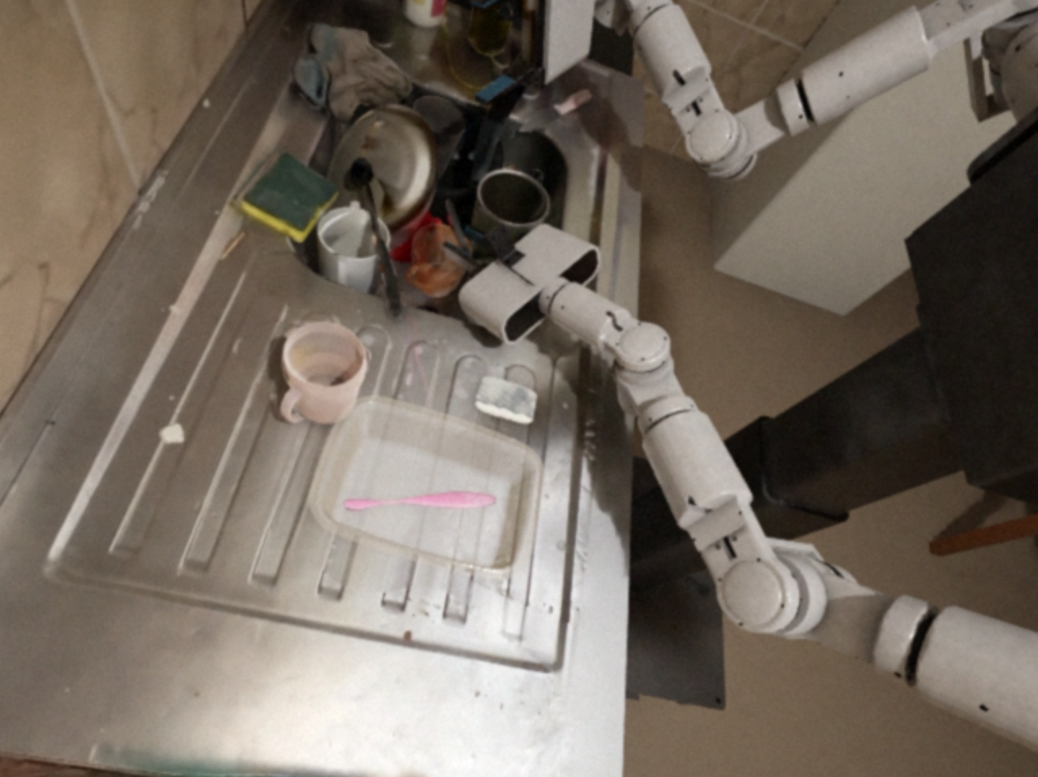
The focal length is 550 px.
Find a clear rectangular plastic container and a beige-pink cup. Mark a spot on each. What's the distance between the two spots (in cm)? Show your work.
Clear rectangular plastic container: pixel (378, 431), depth ≈ 60.9 cm
Beige-pink cup: pixel (334, 382), depth ≈ 64.0 cm
Gap in the image plane ≈ 8.1 cm
Depth gap = 64.0 - 60.9 = 3.1 cm
Straight-line distance = sqrt(gap in the image plane^2 + depth gap^2) = sqrt(8.1^2 + 3.1^2) = 8.7 cm
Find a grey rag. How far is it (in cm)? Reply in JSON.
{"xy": [368, 65], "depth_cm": 81.1}
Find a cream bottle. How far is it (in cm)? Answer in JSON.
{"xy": [427, 0], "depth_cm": 93.5}
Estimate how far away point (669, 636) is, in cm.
126.0
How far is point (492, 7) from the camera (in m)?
0.914
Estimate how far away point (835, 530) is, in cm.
187.7
